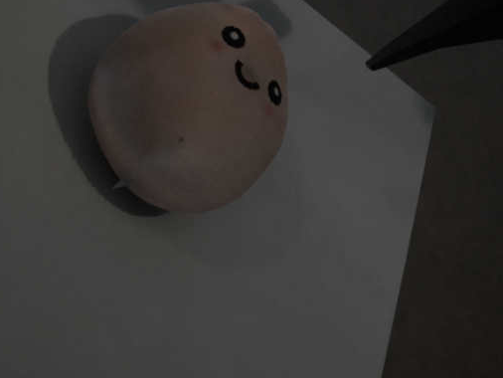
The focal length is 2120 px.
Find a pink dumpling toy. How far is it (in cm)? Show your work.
Location: (188, 74)
Opposite edges: (173, 7), (207, 210)
Span in the image = √((207 - 173)² + (210 - 7)²) = 206 px
True span ≈ 9.0 cm
Distance = focal length × true span / span in the image = 2120 × 9.0 / 206 = 92.6 cm
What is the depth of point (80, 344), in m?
0.889
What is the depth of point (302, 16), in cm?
107.0
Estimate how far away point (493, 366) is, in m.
2.247
